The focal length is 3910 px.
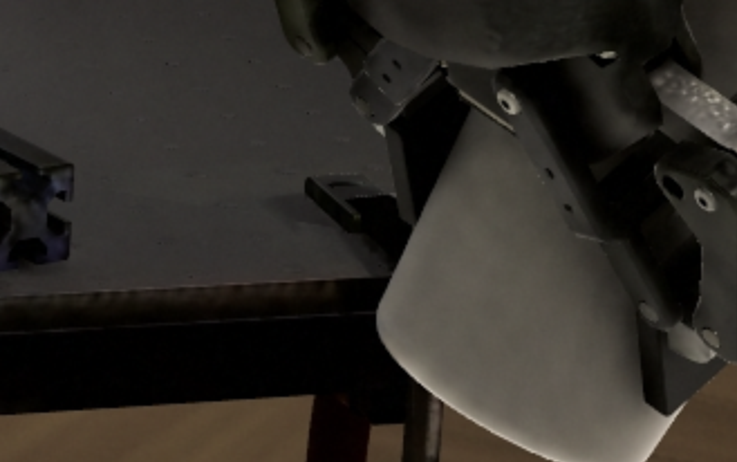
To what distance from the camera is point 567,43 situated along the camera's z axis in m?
0.741

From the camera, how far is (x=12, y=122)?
4.189 ft

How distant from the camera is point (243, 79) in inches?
52.85

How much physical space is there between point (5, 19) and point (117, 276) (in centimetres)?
27.1

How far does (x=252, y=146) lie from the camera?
1.271 meters

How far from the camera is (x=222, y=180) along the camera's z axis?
1235mm

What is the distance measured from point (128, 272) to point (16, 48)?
23.0 cm

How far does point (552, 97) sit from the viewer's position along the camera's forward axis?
77.8cm

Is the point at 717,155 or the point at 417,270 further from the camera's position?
the point at 417,270

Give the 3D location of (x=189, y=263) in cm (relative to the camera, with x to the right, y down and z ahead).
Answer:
(-5.3, 1.0, 115.8)

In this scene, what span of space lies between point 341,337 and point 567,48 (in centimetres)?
42.5

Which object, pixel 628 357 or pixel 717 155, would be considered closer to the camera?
pixel 717 155

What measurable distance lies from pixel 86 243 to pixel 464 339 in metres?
0.351

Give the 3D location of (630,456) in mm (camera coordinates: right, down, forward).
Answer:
(57, 49, 849)

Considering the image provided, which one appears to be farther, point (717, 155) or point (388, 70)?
point (388, 70)

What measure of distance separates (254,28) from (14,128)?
159mm

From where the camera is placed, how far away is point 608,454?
0.843 meters

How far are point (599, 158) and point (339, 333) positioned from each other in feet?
1.243

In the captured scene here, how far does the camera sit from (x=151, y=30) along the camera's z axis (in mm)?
1392

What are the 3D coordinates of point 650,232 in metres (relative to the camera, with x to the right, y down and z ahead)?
(0.058, 0.000, 0.805)

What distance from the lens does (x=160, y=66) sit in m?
1.350
